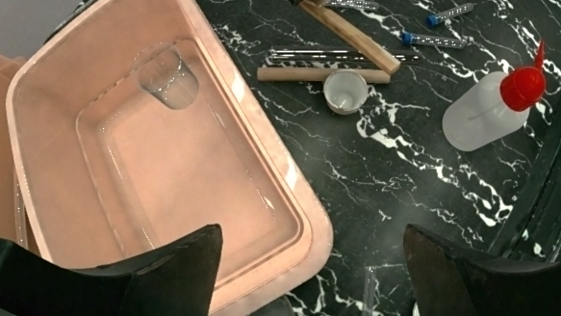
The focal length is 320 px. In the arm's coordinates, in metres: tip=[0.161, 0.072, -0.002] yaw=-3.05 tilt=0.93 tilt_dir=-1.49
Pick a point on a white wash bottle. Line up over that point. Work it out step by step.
White wash bottle: at (493, 122)
Spot straight below the gripper: (311, 220)
Gap right in the picture ≈ 0.164 m
Gap up in the picture ≈ 0.073 m
Picture right, in the arm's axes = (cos(yaw), sin(yaw)) = (cos(-3.05), sin(-3.05)) = (-0.996, -0.091)
Picture up, in the arm's axes = (-sin(yaw), cos(yaw)) = (0.091, -0.996)
Move = gap right * picture right + gap up * picture up = 0.164 * (-0.996, -0.091) + 0.073 * (0.091, -0.996) = (-0.157, -0.088) m
New position = tip + move = (0.161, 0.072) + (-0.157, -0.088) = (0.004, -0.016) m
Distance to move = sqrt((-0.157)^2 + (-0.088)^2) = 0.180 m
Lined up already (within 0.02 m)? 0.180 >= 0.02, so no
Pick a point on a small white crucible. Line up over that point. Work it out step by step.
Small white crucible: at (344, 85)
Spot straight below the gripper: (311, 220)
Gap right in the picture ≈ 0.040 m
Gap up in the picture ≈ 0.144 m
Picture right, in the arm's axes = (cos(yaw), sin(yaw)) = (cos(-3.05), sin(-3.05)) = (-0.996, -0.091)
Picture up, in the arm's axes = (-sin(yaw), cos(yaw)) = (0.091, -0.996)
Move = gap right * picture right + gap up * picture up = 0.040 * (-0.996, -0.091) + 0.144 * (0.091, -0.996) = (-0.027, -0.147) m
New position = tip + move = (0.161, 0.072) + (-0.027, -0.147) = (0.134, -0.075) m
Distance to move = sqrt((-0.027)^2 + (-0.147)^2) = 0.149 m
Lined up already (within 0.02 m)? 0.149 >= 0.02, so no
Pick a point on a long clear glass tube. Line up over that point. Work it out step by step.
Long clear glass tube: at (324, 53)
Spot straight below the gripper: (311, 220)
Gap right in the picture ≈ 0.020 m
Gap up in the picture ≈ 0.181 m
Picture right, in the arm's axes = (cos(yaw), sin(yaw)) = (cos(-3.05), sin(-3.05)) = (-0.996, -0.091)
Picture up, in the arm's axes = (-sin(yaw), cos(yaw)) = (0.091, -0.996)
Move = gap right * picture right + gap up * picture up = 0.020 * (-0.996, -0.091) + 0.181 * (0.091, -0.996) = (-0.003, -0.182) m
New position = tip + move = (0.161, 0.072) + (-0.003, -0.182) = (0.158, -0.110) m
Distance to move = sqrt((-0.003)^2 + (-0.182)^2) = 0.182 m
Lined up already (within 0.02 m)? 0.182 >= 0.02, so no
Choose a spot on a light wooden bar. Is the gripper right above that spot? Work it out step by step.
Light wooden bar: at (342, 30)
Spot straight below the gripper: (311, 220)
Gap right in the picture ≈ 0.031 m
Gap up in the picture ≈ 0.154 m
Picture right, in the arm's axes = (cos(yaw), sin(yaw)) = (cos(-3.05), sin(-3.05)) = (-0.996, -0.091)
Picture up, in the arm's axes = (-sin(yaw), cos(yaw)) = (0.091, -0.996)
Move = gap right * picture right + gap up * picture up = 0.031 * (-0.996, -0.091) + 0.154 * (0.091, -0.996) = (-0.017, -0.156) m
New position = tip + move = (0.161, 0.072) + (-0.017, -0.156) = (0.144, -0.084) m
Distance to move = sqrt((-0.017)^2 + (-0.156)^2) = 0.157 m
Lined up (within 0.02 m)? 0.157 >= 0.02, so no
